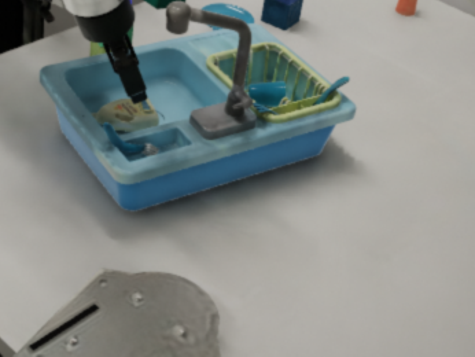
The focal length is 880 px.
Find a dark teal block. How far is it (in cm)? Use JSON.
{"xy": [287, 19], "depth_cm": 163.2}
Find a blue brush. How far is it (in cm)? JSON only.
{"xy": [144, 148], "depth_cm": 114.6}
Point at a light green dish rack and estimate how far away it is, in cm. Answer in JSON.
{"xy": [288, 113], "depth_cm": 122.8}
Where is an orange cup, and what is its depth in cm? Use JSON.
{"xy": [407, 4], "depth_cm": 174.4}
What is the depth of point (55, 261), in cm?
108.7
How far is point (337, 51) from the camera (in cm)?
160.5
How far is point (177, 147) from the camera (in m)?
1.192
